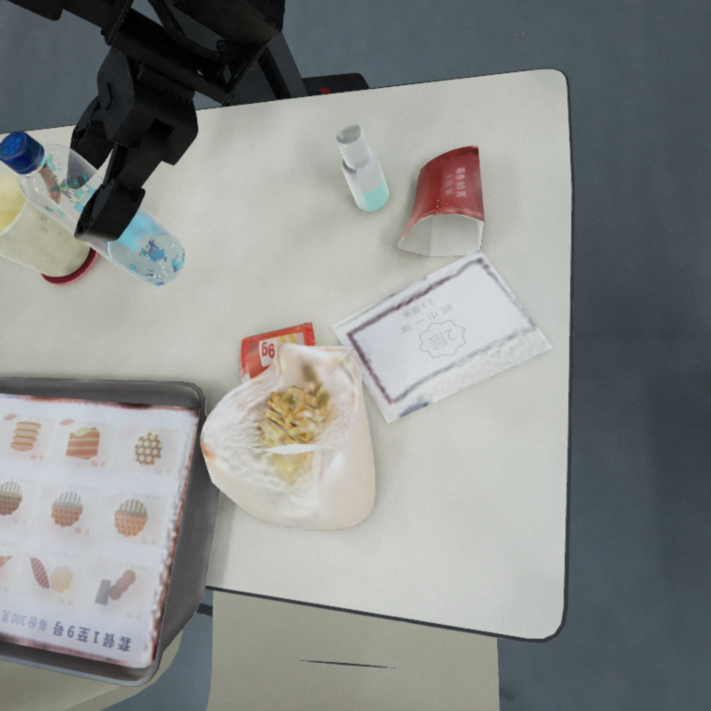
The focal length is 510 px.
If I'm looking through this camera, how far away is the spot at pixel (293, 68) in millimeters? The spot at pixel (293, 68) appears at a camera distance of 998 mm.
Which object has the greater depth, the clear water bottle seen at (68, 178) or the spot at pixel (81, 440)? Comparing how far the clear water bottle seen at (68, 178) and the spot at pixel (81, 440) are from the camera, the farther is the spot at pixel (81, 440).
Tell me the distance from the viewpoint to the spot at pixel (46, 243). Use millimeters. The spot at pixel (46, 243) sits 602 mm from the camera.
Quick one: how much further out is the small bottle seen at (371, 187) than the paper food bag seen at (338, 443) in millimeters? The small bottle seen at (371, 187) is farther from the camera than the paper food bag seen at (338, 443) by 85 mm.
What is the distance between the camera and the flat white packet seen at (416, 344) in millimeters? The camera depth at the flat white packet seen at (416, 344) is 520 mm.
Is the spot at pixel (56, 248) at less than 1000 mm from the camera? yep
Depth of the spot at pixel (154, 594) from the viewer in millimeters? The camera is separated from the spot at pixel (154, 594) by 508 mm.
How far does the camera sit from the spot at pixel (172, 471) in millimeters? Along the camera's viewing axis, the spot at pixel (172, 471) is 543 mm out.
